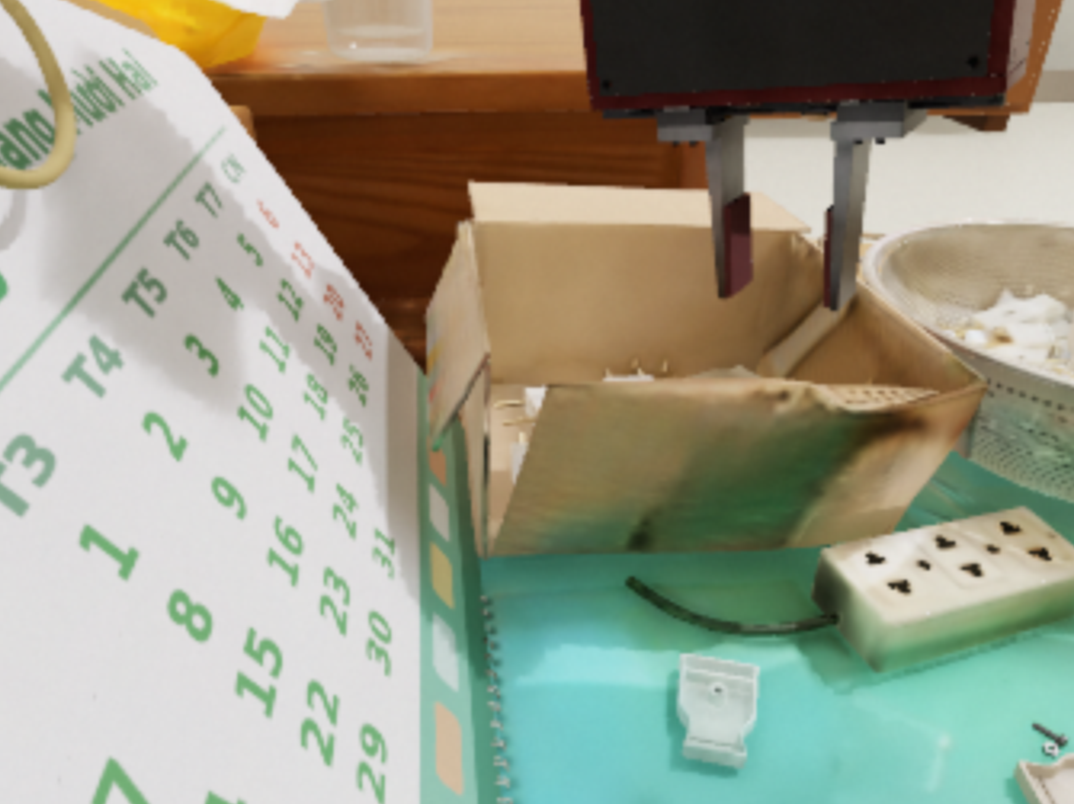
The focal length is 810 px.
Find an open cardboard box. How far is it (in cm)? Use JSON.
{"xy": [652, 478], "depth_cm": 32.8}
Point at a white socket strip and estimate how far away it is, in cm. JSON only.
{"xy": [937, 613], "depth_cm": 29.9}
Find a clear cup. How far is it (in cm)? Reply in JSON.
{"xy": [392, 11], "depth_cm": 50.2}
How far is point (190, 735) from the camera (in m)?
0.156
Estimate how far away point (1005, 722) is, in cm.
28.9
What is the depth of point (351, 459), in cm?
28.8
